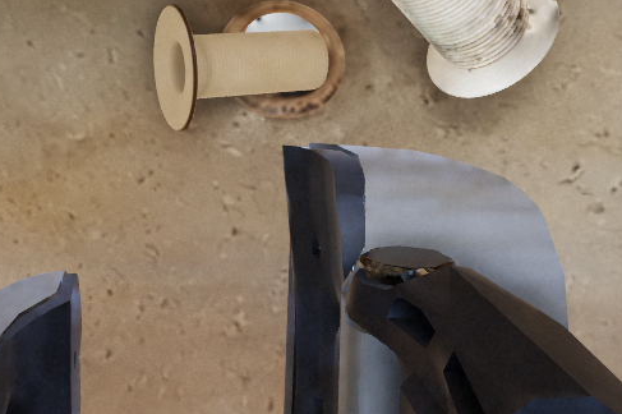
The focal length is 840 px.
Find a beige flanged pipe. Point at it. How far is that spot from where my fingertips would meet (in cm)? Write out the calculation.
Where the fingertips would meet: pixel (180, 329), depth ≈ 12.1 cm
Beige flanged pipe: pixel (247, 54), depth ≈ 37.2 cm
Forward = object depth - fingertip depth = 37.2 - 12.1 = 25.1 cm
Right of the fingertips ≈ 1.6 cm
Down from the fingertips ≈ -5.9 cm
Distance = √(forward² + right² + down²) = √(25.1² + 1.6² + (-5.9)²) = 25.8 cm
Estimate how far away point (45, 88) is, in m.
0.417
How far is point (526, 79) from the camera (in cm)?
37.5
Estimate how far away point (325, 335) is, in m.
0.092
